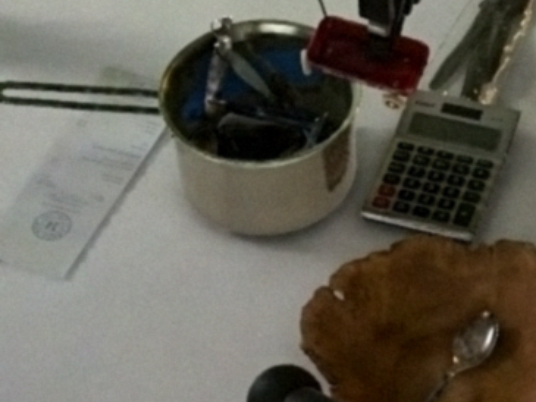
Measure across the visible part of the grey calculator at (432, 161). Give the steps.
Real size: about 10.2 cm
Edge pixels: (389, 147), (496, 183)
Apparent size = sqrt((496 - 389)^2 + (183 - 147)^2) = 113 px
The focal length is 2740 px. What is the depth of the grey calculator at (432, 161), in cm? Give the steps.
Depth = focal length * real size / apparent size = 2740 * 10.2 / 113 = 247.3 cm
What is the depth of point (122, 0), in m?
2.568
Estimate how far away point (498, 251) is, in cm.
226.5
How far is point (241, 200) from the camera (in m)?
2.307
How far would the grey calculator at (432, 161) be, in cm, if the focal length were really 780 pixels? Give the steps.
Depth = focal length * real size / apparent size = 780 * 10.2 / 113 = 70.4 cm
